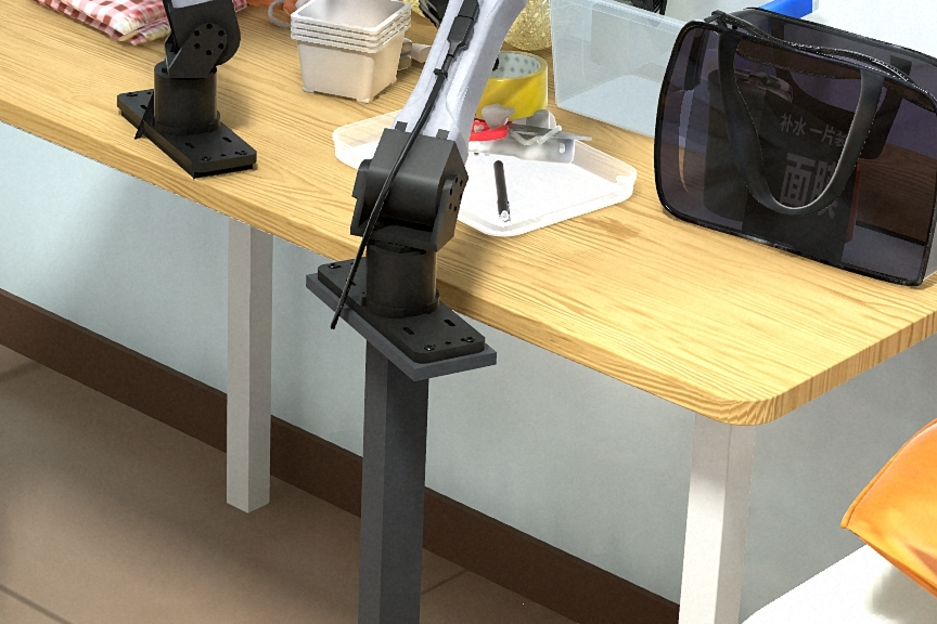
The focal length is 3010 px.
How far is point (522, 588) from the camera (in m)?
3.681
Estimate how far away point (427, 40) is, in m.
3.308
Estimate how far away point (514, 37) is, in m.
3.252
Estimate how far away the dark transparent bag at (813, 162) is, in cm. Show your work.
True span: about 21.4 cm
Edge pixels: (789, 252), (850, 32)
Apparent span = sqrt((850 - 789)^2 + (252 - 32)^2) = 228 px
Distance from the camera = focal length * true span / apparent span = 3010 * 21.4 / 228 = 282.5 cm
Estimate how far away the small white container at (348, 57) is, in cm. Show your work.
True span: about 11.1 cm
Edge pixels: (298, 52), (400, 52)
Apparent span = 400 - 298 = 102 px
Distance from the camera = focal length * true span / apparent span = 3010 * 11.1 / 102 = 327.6 cm
